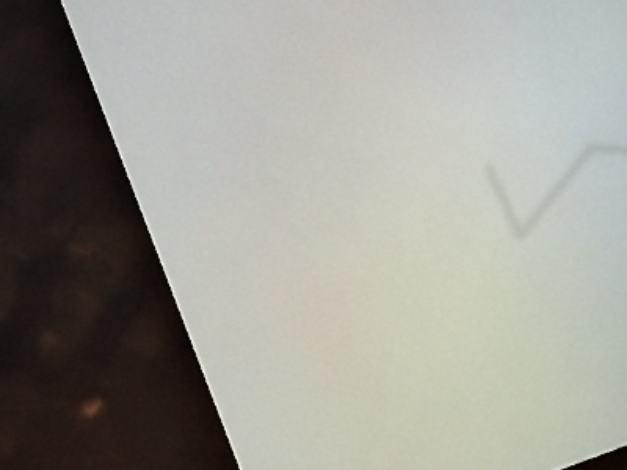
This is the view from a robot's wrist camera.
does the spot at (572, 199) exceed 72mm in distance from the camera Yep.
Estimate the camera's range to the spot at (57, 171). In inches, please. Around 7.3in.
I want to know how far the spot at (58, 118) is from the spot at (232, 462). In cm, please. Around 4.9cm.
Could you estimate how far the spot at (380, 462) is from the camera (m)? Around 0.167m.
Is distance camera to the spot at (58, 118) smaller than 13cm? Nope.
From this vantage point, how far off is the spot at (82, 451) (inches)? Around 7.0in.
